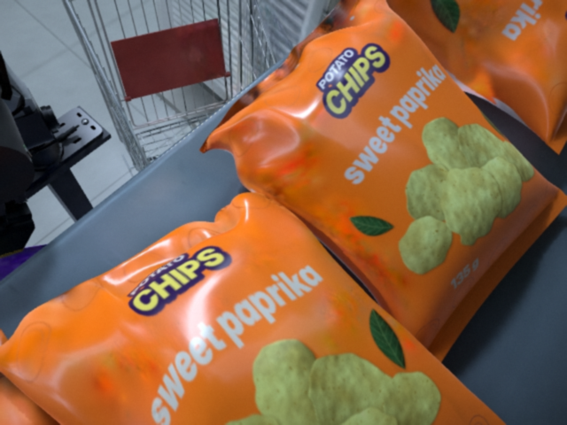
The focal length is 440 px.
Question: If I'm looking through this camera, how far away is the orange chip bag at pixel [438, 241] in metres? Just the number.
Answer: 0.291

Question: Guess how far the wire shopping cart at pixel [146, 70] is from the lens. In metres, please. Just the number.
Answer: 1.142

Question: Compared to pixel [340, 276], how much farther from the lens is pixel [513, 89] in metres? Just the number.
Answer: 0.116

